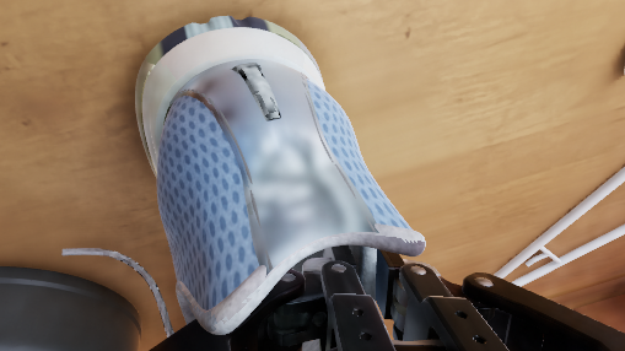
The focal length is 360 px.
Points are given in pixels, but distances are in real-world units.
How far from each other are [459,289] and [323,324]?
4.7 centimetres

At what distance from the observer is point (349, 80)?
17.6cm

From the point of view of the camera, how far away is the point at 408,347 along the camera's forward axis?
0.304 ft

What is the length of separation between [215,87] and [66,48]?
75mm

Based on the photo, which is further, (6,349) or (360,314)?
(6,349)

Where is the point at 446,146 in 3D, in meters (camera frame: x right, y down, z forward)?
(0.080, -0.018, 0.226)

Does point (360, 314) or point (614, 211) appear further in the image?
point (614, 211)

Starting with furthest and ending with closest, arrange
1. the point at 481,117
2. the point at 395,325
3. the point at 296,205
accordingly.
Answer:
1. the point at 481,117
2. the point at 395,325
3. the point at 296,205

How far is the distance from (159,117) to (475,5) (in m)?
0.145

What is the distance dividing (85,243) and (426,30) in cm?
21.7

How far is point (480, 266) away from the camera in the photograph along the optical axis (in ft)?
1.166

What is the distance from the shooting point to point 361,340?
0.082 metres

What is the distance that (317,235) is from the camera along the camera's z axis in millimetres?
84

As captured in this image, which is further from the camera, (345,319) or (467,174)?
(467,174)

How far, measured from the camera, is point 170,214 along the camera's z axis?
0.350ft

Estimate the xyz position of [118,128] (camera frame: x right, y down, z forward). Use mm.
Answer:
(-90, -22, 161)

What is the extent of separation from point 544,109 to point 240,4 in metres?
0.189

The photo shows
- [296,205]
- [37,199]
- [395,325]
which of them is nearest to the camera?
[296,205]

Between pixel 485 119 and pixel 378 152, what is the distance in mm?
65

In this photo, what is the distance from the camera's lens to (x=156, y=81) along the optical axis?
4.96 inches

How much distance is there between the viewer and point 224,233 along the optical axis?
0.283 ft

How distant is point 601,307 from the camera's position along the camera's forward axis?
50.9 cm

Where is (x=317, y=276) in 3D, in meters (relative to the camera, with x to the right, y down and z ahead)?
(0.001, 0.035, 0.128)
